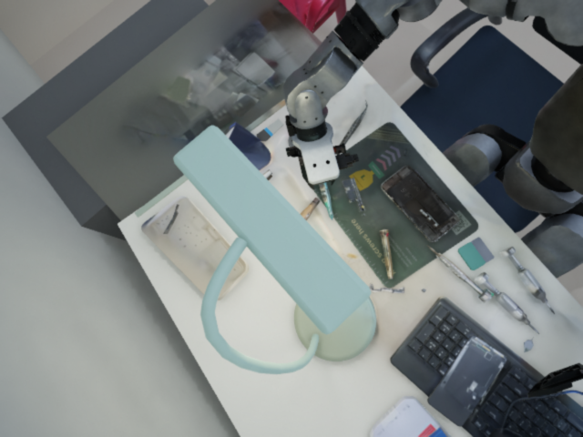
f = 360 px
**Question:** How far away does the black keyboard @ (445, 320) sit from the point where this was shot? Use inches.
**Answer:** 23.8 inches

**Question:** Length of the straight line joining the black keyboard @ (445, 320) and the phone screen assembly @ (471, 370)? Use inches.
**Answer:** 3.2 inches

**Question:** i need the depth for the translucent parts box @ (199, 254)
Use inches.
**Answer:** 25.8 inches

